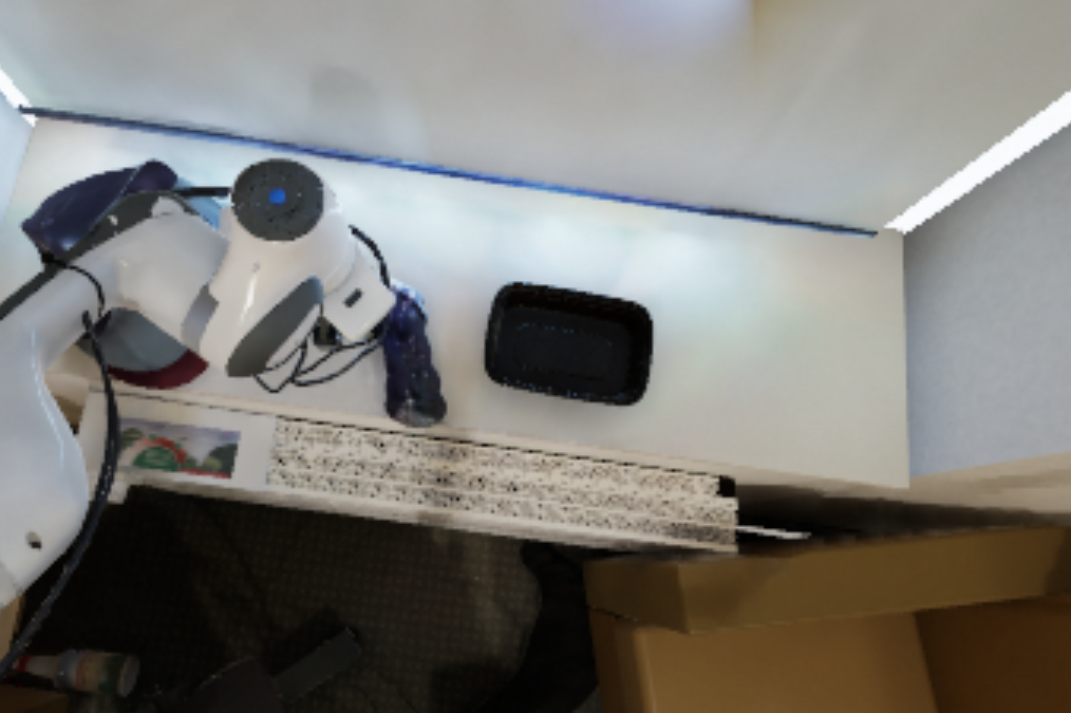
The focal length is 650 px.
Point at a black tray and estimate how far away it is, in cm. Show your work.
Pixel: (594, 331)
Edge pixels: (484, 329), (652, 357)
Apparent span = √((652 − 484)² + (357 − 329)²) = 170 px
True span ≈ 22.8 cm
Depth = focal length × true span ÷ apparent span = 650 × 22.8 ÷ 170 = 87.2 cm
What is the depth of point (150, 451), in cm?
103.3
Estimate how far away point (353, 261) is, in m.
0.62
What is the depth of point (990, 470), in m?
0.81
